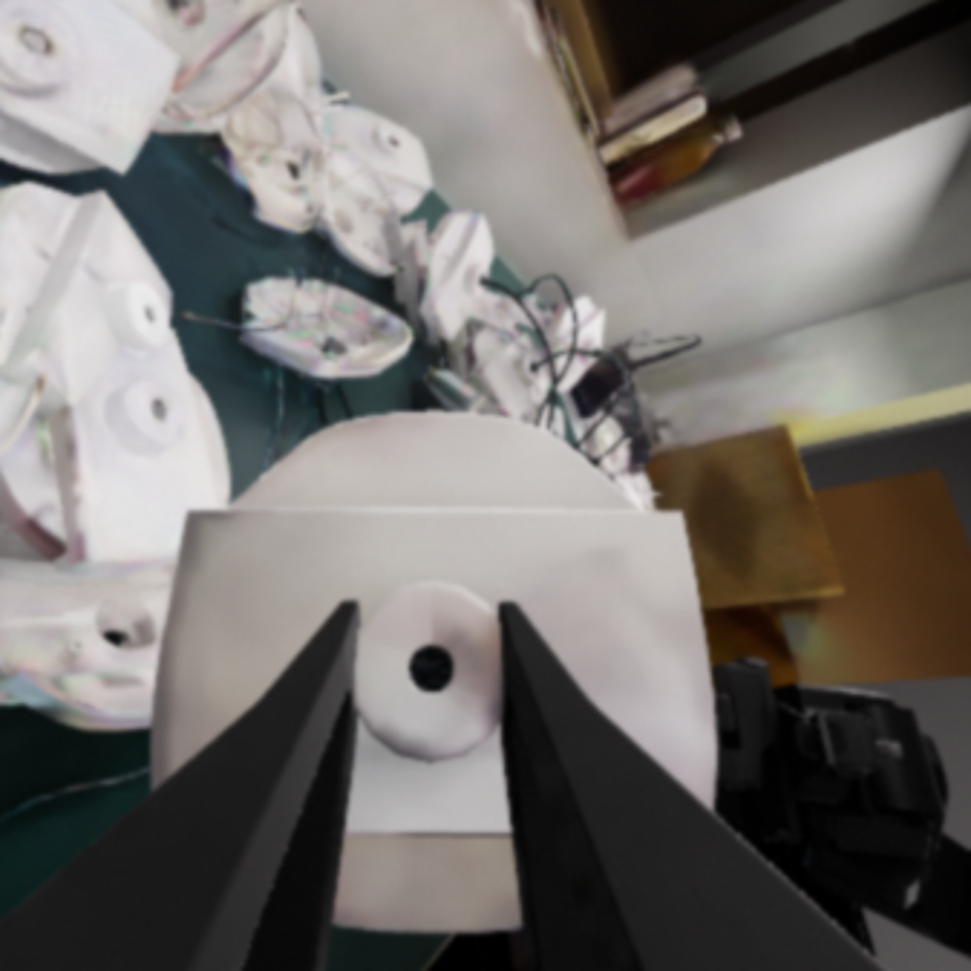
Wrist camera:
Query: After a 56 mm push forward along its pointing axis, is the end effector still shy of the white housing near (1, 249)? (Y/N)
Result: Y
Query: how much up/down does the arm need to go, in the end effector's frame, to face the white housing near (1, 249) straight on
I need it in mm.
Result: 45 mm up
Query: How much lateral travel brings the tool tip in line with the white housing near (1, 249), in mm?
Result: 152 mm left
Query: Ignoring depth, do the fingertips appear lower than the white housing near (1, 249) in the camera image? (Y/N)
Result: Y
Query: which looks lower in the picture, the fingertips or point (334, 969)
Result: point (334, 969)
